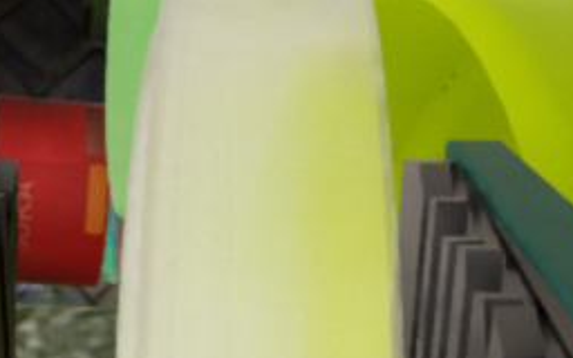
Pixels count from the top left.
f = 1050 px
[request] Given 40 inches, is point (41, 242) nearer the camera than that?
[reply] Yes
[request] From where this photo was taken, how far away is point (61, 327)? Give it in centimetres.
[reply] About 27.1 centimetres.
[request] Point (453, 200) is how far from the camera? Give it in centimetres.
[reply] About 6.5 centimetres from the camera.
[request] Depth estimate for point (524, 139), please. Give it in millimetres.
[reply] Around 89 millimetres.
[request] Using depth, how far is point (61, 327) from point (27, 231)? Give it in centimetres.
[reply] 21.1 centimetres or so.
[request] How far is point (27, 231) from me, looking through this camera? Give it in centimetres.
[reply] It's roughly 47.3 centimetres from the lens.
